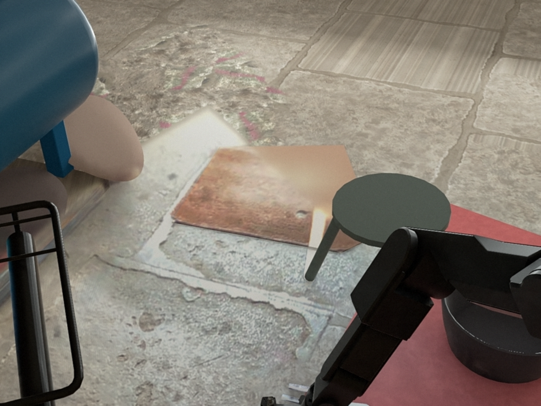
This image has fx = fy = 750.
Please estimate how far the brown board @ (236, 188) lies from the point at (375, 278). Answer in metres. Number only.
1.13
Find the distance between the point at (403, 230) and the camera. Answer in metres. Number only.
1.20
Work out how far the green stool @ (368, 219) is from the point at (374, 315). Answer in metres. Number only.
0.43
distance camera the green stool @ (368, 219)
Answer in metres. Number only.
1.61
